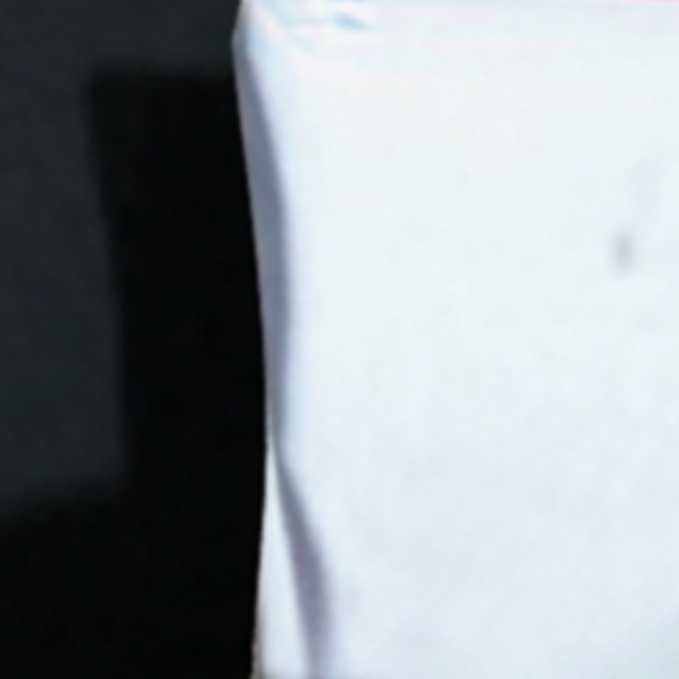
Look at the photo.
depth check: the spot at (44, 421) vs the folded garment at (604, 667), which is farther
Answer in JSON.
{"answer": "spot at (44, 421)"}

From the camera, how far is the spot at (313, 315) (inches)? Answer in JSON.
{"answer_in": 4.2}

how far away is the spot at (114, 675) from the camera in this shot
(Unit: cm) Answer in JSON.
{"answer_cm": 21.6}

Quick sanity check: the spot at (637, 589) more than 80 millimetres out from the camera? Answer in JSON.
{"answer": true}

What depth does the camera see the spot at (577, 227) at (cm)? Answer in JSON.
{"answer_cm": 11.1}

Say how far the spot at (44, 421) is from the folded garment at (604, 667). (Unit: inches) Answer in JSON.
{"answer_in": 4.3}

